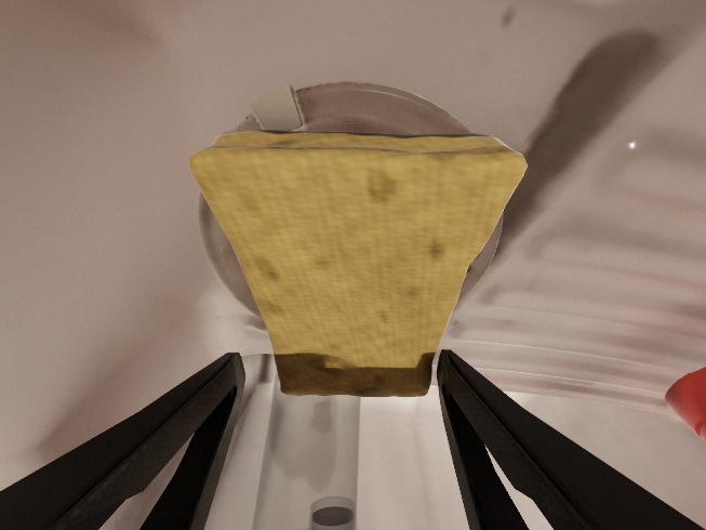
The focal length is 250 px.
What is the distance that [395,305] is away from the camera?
73mm

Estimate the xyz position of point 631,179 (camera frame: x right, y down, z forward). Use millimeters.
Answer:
(68, -21, 61)

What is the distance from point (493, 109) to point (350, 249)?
0.053 m

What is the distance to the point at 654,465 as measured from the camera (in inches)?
10.02

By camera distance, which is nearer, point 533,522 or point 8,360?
point 8,360

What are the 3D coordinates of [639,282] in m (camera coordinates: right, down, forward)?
(0.103, 0.007, 0.090)

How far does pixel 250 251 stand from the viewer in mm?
61

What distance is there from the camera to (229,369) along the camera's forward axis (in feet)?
0.275

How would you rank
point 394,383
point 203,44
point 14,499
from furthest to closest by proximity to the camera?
point 394,383 → point 203,44 → point 14,499

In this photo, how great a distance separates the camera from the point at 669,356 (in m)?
0.120

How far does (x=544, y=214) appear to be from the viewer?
71 mm

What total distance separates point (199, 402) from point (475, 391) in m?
0.075

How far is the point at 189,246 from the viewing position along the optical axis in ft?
0.292

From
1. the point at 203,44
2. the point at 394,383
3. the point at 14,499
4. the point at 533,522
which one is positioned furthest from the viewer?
the point at 533,522

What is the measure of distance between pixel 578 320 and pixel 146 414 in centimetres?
15.2

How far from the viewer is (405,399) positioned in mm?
401

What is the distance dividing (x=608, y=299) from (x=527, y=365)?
0.170 feet

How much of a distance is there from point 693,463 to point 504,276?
35.6 centimetres

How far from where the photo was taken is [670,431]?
248mm

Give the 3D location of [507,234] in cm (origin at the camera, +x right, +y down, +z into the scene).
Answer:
(4.9, -1.0, 7.9)

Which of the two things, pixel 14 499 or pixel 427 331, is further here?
pixel 427 331

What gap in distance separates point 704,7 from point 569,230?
0.045 metres

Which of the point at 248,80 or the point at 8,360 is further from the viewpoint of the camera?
the point at 248,80
